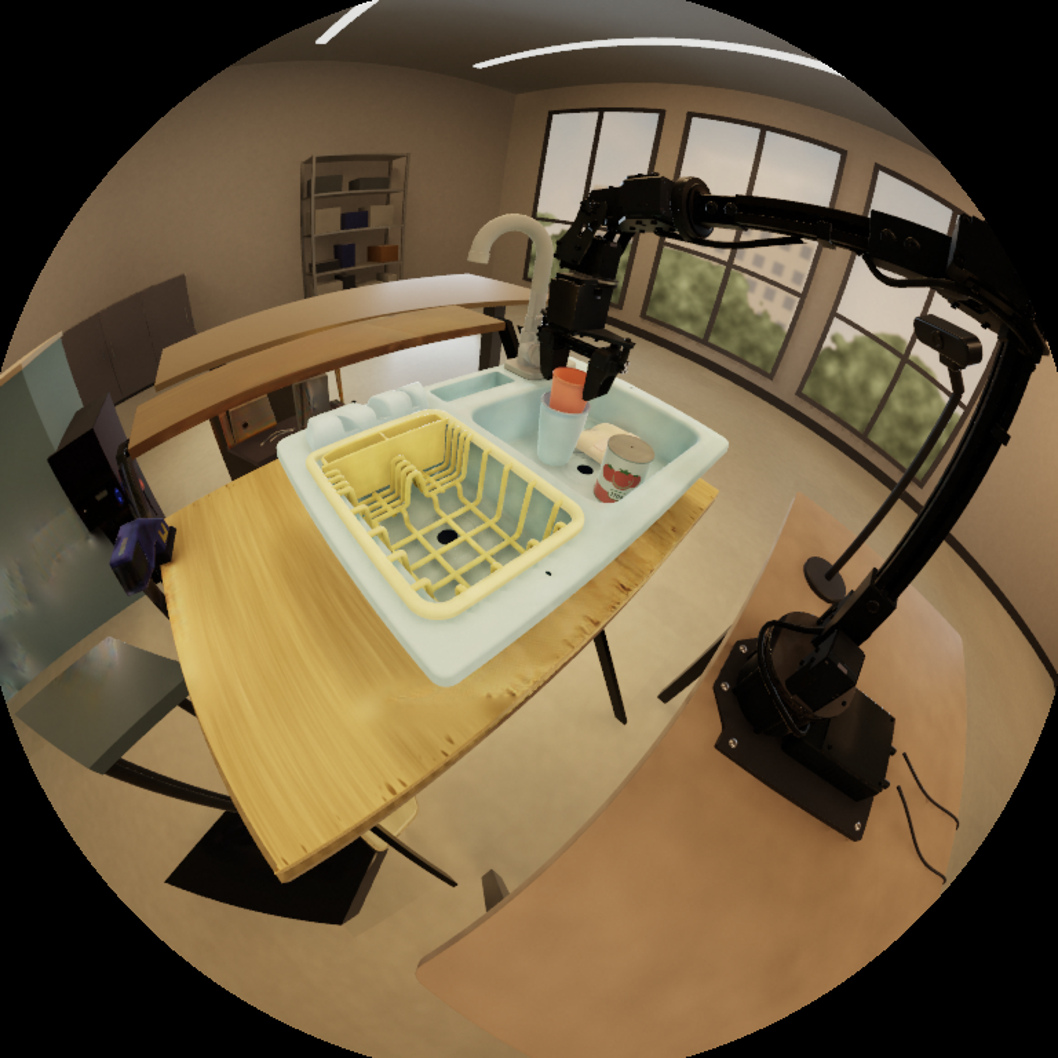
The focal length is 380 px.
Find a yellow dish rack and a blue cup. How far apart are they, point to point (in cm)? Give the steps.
Yellow dish rack: at (394, 456), depth: about 29.6 cm
Blue cup: at (558, 448), depth: about 37.2 cm
Offset across the image: about 14.1 cm
Depth offset = 37.2 - 29.6 = 7.6 cm
Distance = sqrt(offset across the image^2 + depth offset^2) = sqrt(14.1^2 + 7.6^2) = 16.0 cm
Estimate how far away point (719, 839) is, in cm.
19.3
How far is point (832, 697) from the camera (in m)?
0.184
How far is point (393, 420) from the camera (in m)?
0.305
